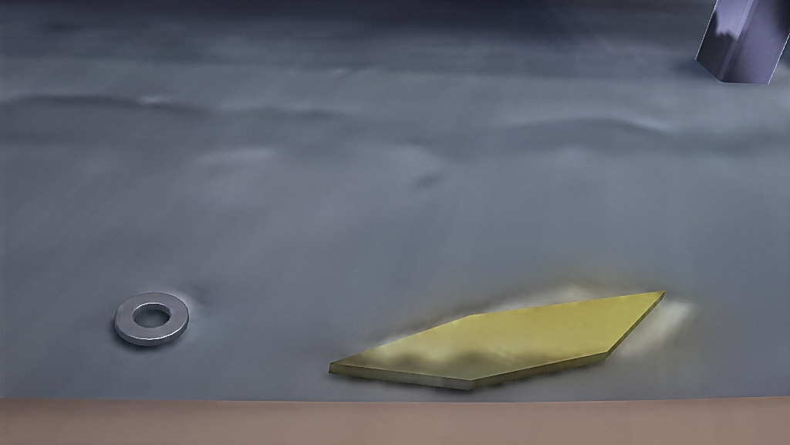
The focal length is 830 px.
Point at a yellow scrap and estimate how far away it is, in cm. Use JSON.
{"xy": [555, 327], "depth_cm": 19.8}
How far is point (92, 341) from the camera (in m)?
0.180
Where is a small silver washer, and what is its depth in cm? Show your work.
Pixel: (150, 300)
Opposite edges: (115, 322), (188, 315)
Apparent size = √((188 − 115)² + (322 − 315)²) = 73 px
True size ≈ 1.6 cm
Distance = focal length × true size / apparent size = 830 × 1.6 / 73 = 18.2 cm
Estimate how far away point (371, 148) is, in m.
0.265
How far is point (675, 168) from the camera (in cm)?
28.1
